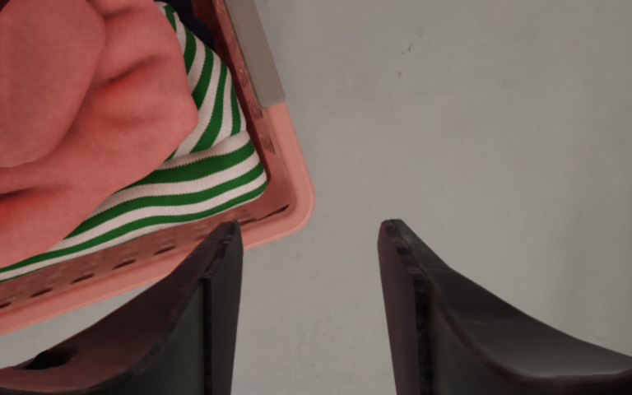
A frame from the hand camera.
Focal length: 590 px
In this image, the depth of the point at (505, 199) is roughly 35 cm.
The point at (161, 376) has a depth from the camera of 8 cm.
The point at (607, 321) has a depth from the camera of 37 cm.
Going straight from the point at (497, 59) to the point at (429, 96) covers 5 cm.
